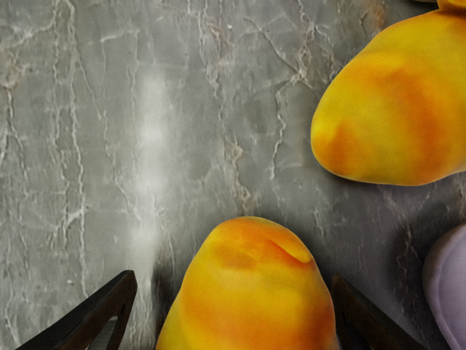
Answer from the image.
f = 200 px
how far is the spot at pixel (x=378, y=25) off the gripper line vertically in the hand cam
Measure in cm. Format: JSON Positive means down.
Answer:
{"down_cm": -11.0}
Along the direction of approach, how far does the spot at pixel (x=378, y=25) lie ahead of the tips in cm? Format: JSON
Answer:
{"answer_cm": 7.6}
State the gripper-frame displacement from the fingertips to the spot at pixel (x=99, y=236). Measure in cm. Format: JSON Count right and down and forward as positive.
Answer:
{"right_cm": -7.3, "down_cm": -0.8, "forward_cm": 2.1}
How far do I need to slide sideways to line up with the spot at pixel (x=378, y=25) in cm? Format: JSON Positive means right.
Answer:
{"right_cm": 7.7}
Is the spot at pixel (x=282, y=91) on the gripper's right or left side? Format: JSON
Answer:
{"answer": "right"}
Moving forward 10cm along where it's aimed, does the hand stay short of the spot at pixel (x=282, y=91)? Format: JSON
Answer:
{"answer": false}
